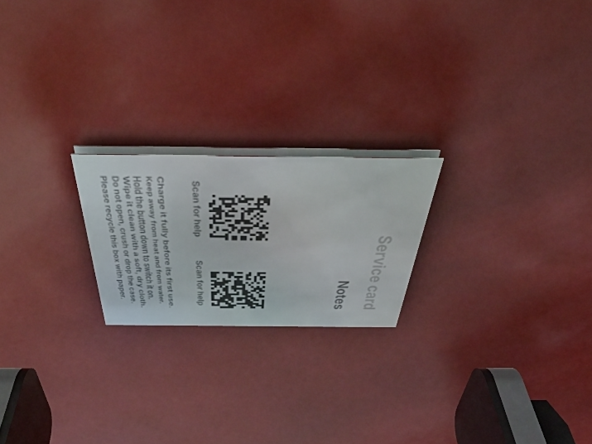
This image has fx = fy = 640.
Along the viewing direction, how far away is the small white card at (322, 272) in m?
0.143 m
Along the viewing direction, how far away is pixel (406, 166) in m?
0.125 m
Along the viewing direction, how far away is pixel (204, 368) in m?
0.172 m
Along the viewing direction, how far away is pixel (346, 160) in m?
0.123 m
